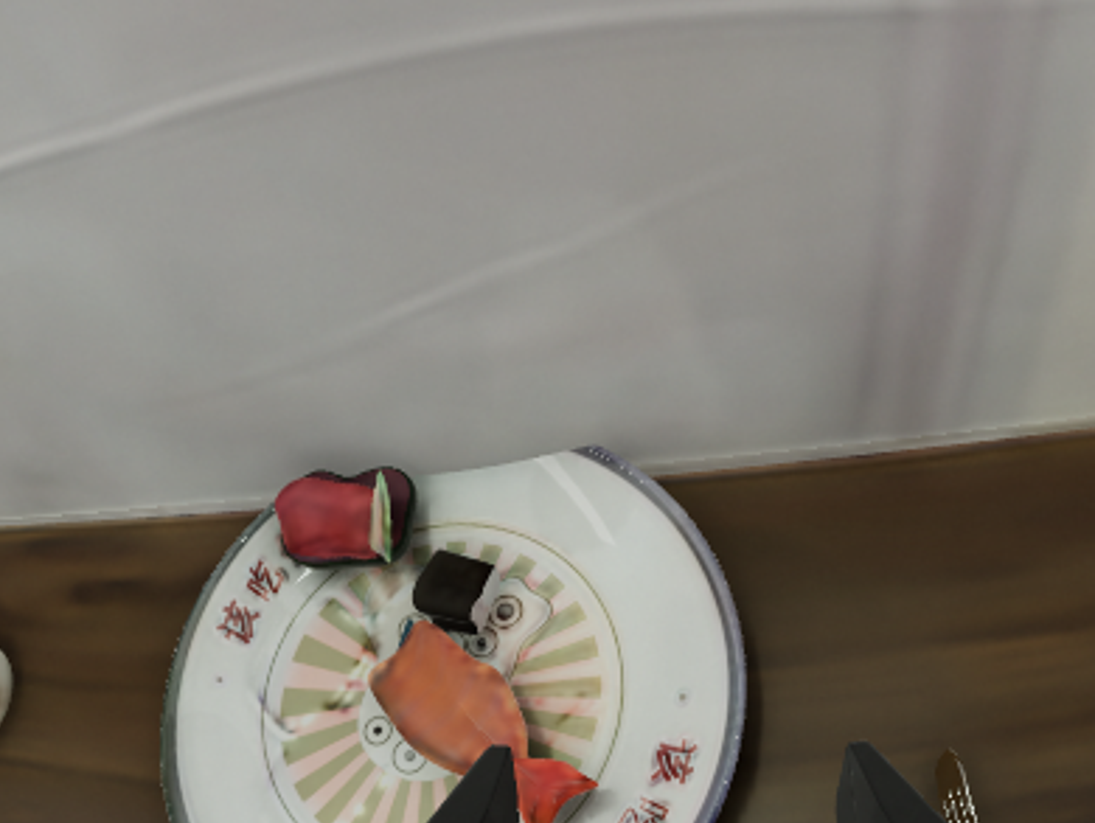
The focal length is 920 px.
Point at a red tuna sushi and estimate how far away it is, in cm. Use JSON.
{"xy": [318, 512], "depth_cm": 28.7}
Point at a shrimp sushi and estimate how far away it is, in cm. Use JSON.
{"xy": [447, 720], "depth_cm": 23.6}
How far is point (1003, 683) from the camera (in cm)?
25.2
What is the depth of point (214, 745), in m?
0.260
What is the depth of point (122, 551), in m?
0.335
